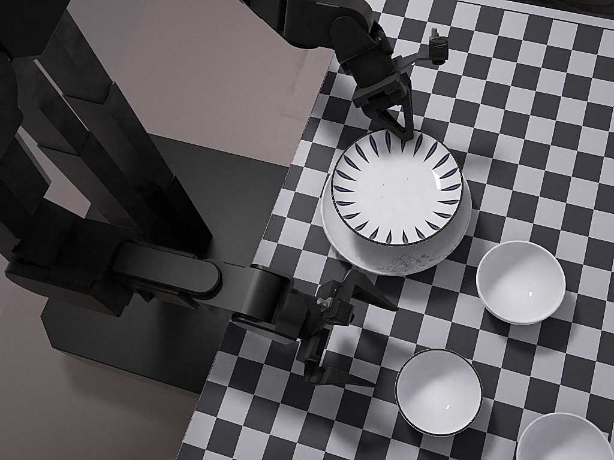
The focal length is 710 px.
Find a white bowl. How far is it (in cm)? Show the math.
Pixel: (509, 287)
Endpoints: (476, 282), (565, 282)
Size in the image = 565 - 476 = 89 px
Actual size ≈ 11.6 cm
Distance = focal length · actual size / size in the image = 710 · 11.6 / 89 = 92.5 cm
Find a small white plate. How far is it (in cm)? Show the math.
Pixel: (376, 169)
Endpoints: (330, 187), (463, 187)
Size in the image = 463 - 330 = 133 px
Actual size ≈ 17.9 cm
Distance = focal length · actual size / size in the image = 710 · 17.9 / 133 = 95.6 cm
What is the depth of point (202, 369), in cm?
165.7
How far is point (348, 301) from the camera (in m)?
0.88
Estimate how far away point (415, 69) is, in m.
1.16
